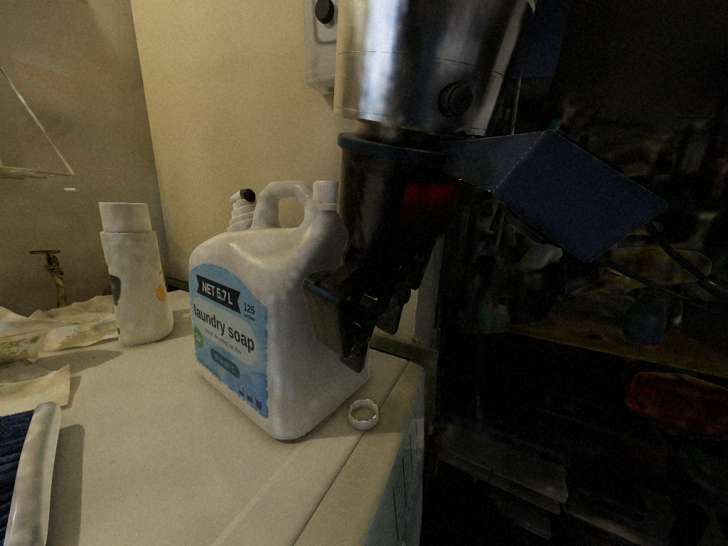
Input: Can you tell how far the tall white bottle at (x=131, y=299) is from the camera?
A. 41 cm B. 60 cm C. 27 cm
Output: A. 41 cm
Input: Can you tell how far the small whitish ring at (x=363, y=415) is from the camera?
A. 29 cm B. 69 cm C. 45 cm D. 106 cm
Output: A. 29 cm
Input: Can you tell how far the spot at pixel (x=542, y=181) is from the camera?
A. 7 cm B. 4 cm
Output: A. 7 cm
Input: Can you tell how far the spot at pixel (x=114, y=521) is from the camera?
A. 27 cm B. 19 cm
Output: B. 19 cm
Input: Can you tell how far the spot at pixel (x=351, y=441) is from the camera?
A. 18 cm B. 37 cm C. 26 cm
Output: C. 26 cm
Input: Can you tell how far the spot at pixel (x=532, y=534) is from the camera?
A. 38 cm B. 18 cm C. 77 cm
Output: C. 77 cm
